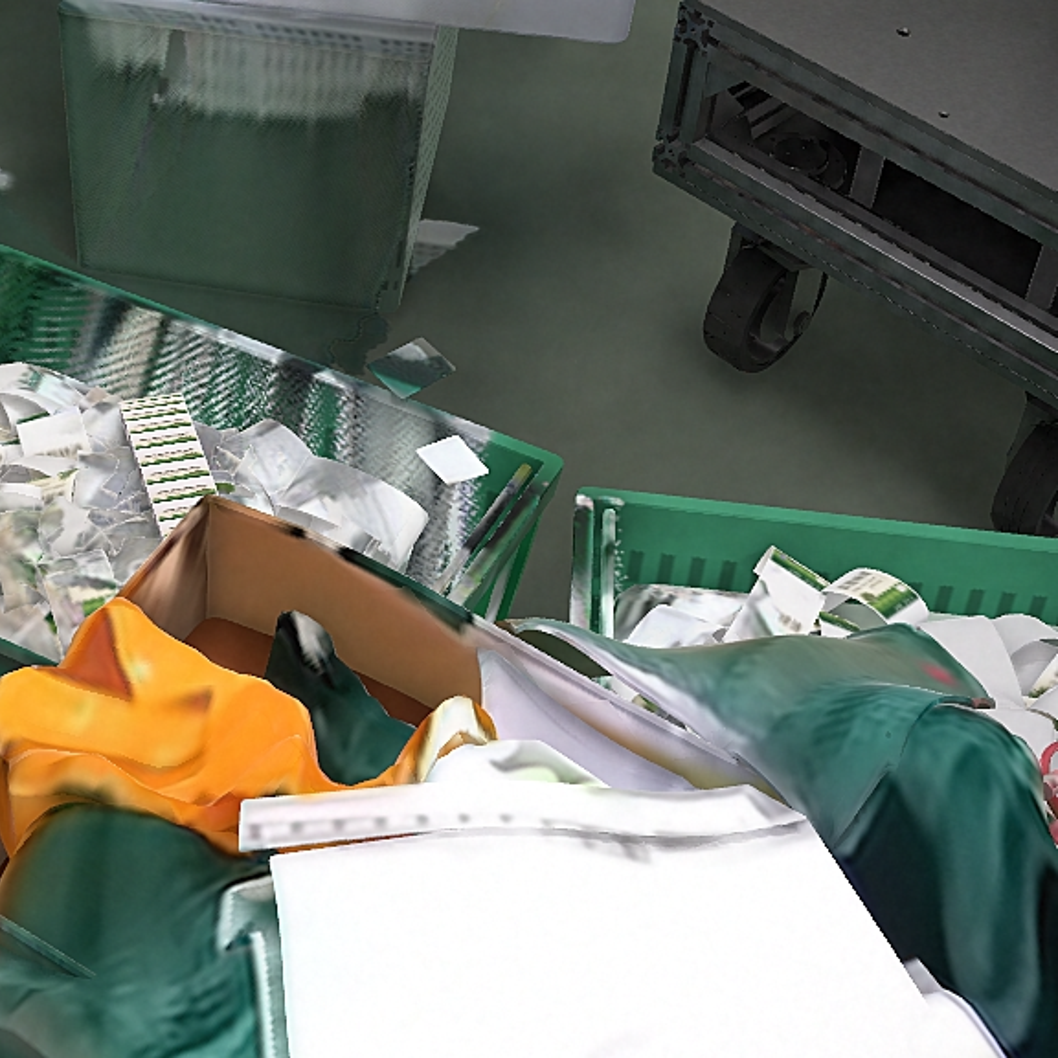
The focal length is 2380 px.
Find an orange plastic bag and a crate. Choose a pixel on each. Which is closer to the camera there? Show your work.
Orange plastic bag: pixel (136, 733), depth ≈ 124.2 cm
Crate: pixel (177, 186), depth ≈ 226.5 cm
Depths: 124.2 < 226.5
Closer: orange plastic bag
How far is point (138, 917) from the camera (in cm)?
116.0
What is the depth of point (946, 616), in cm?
182.6
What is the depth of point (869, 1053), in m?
1.129
